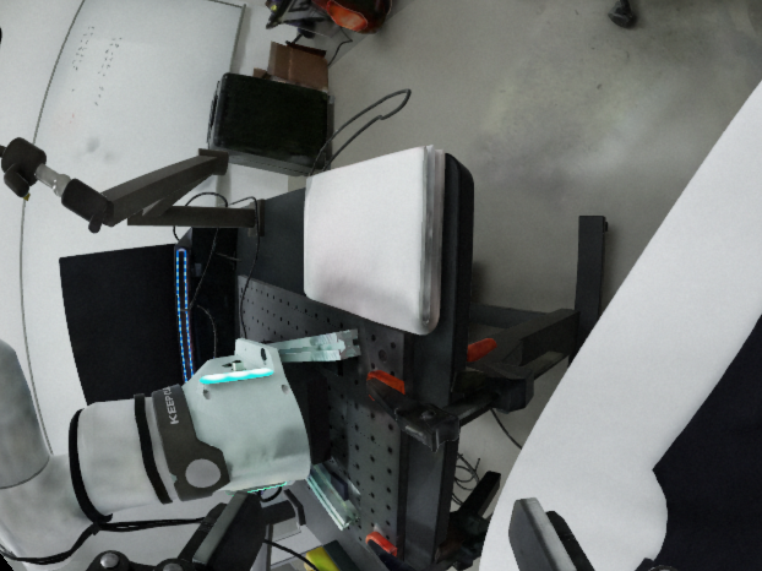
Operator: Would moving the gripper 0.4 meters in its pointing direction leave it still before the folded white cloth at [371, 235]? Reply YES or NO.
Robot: NO
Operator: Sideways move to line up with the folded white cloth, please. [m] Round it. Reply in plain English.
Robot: 0.02 meters to the left to line up with the folded white cloth.
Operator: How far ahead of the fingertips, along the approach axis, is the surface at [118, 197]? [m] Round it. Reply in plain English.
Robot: Roughly 0.09 meters ahead of the tips.
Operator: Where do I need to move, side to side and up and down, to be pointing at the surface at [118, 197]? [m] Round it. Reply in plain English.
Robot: Shift 0.20 meters to the left and 0.13 meters up.
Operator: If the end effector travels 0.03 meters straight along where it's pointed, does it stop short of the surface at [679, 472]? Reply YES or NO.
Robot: NO
